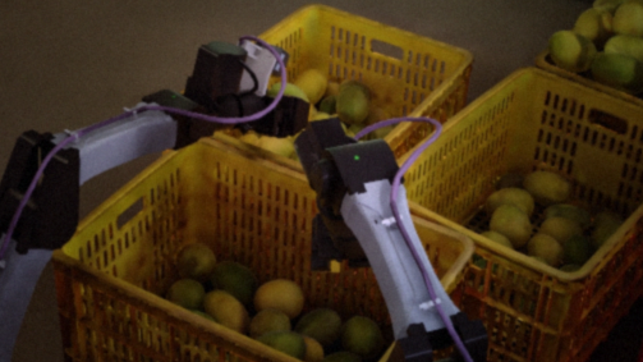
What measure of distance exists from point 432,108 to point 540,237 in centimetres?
28.6

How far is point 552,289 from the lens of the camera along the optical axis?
60.22 inches

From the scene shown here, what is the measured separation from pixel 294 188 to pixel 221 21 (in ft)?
3.288

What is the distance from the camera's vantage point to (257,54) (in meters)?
1.680

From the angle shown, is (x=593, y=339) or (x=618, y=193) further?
(x=618, y=193)

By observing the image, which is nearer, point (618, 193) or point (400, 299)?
point (400, 299)

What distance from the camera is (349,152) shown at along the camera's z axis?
1204 mm

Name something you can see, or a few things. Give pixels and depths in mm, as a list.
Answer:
- mango (366, 334): 1691 mm
- yellow crate (298, 40): 2130 mm

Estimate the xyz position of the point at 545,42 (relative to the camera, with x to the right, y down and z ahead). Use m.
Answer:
(0.513, -0.316, 2.582)

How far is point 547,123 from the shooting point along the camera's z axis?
6.560ft

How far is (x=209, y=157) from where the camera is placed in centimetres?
174.5

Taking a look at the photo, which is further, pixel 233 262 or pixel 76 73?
pixel 76 73

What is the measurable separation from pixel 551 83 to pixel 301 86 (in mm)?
474

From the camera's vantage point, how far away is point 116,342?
1.542m

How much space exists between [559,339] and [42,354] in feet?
2.513

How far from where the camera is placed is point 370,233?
116.5cm

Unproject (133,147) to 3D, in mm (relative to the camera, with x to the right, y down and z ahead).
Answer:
(-248, -44, 1485)

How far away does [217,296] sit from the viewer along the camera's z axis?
174.5 cm
